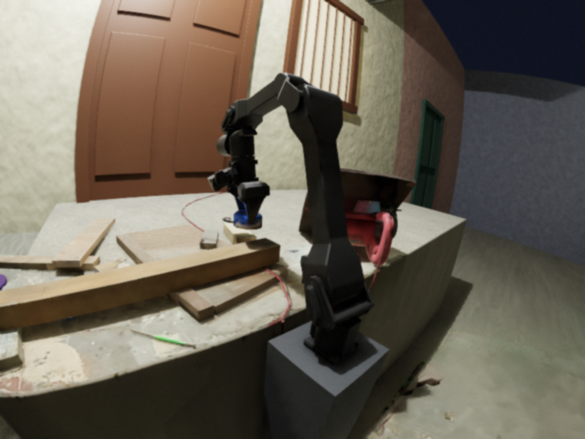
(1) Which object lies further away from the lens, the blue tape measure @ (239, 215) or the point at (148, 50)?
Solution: the point at (148, 50)
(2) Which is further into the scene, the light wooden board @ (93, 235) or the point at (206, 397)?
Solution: the light wooden board @ (93, 235)
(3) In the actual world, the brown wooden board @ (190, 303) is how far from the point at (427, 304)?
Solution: 145.9 centimetres
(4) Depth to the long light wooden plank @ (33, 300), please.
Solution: 23.0 centimetres
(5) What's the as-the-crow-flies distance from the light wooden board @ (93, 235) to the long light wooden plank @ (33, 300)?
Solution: 40.0 centimetres
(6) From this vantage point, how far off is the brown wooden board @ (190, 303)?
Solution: 39.4 centimetres
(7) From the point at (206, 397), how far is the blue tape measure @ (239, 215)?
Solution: 39.8 centimetres
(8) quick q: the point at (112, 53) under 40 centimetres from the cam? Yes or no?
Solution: no
